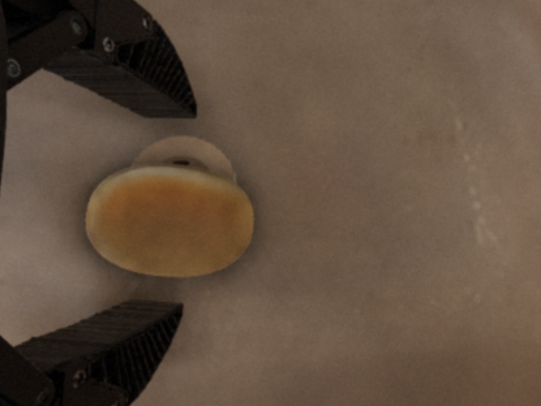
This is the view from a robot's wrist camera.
Query: Work out how far the soap bar near (164, 237) is from the camera's viewpoint. Reply in plain English.
Result: The range from the camera to the soap bar near (164, 237) is 7.6 inches.
Query: What's the distance from my viewpoint to the spot at pixel (115, 393)? Reply in plain English.
Result: The camera sees the spot at pixel (115, 393) at a depth of 5.5 inches.
Query: distance from camera to the spot at pixel (153, 104)? Reply in plain English.
Result: In this image, the depth of the spot at pixel (153, 104) is roughly 6.6 inches.
Query: The spot at pixel (207, 224) or the spot at pixel (104, 80), which one's closer? Reply in plain English.
Result: Of the spot at pixel (104, 80) and the spot at pixel (207, 224), the camera is closer to the spot at pixel (104, 80).
Query: What's the camera's distance to the spot at pixel (103, 73)? Reply in plain English.
Result: Along the camera's viewing axis, the spot at pixel (103, 73) is 5.3 inches out.
Query: Tell me how far it is between the spot at pixel (176, 324) and the spot at pixel (104, 80). Reply in plain English.
Result: Measured in 3D, the distance from the spot at pixel (176, 324) to the spot at pixel (104, 80) is 4.1 inches.
Query: which is deeper the spot at pixel (77, 35) or the spot at pixel (176, 324)
Reply in plain English.
Result: Between the spot at pixel (77, 35) and the spot at pixel (176, 324), the one lying at greater depth is the spot at pixel (176, 324).
